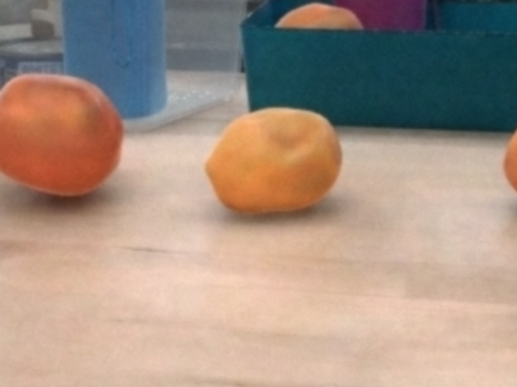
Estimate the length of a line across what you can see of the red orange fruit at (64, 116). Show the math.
True size ≈ 6.4 cm
Edge pixels: (30, 186), (83, 79)
Size in the image = √((83 − 30)² + (186 − 79)²) = 119 px
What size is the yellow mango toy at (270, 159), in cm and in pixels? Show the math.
True size ≈ 7.4 cm
Edge pixels: (205, 165), (341, 153)
Size in the image = √((341 − 205)² + (165 − 153)²) = 137 px
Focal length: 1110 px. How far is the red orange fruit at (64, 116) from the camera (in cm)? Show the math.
Depth = focal length × true size ÷ size in the image = 1110 × 6.4 ÷ 119 = 59.7 cm
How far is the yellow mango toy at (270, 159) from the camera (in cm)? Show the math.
Depth = focal length × true size ÷ size in the image = 1110 × 7.4 ÷ 137 = 60.0 cm
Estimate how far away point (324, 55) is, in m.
0.752
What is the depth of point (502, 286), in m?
0.494
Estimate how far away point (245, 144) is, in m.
0.563
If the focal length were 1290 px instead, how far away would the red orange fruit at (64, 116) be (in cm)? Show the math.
Depth = focal length × true size ÷ size in the image = 1290 × 6.4 ÷ 119 = 69.4 cm
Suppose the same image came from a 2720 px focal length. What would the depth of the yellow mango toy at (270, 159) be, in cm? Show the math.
Depth = focal length × true size ÷ size in the image = 2720 × 7.4 ÷ 137 = 146.9 cm
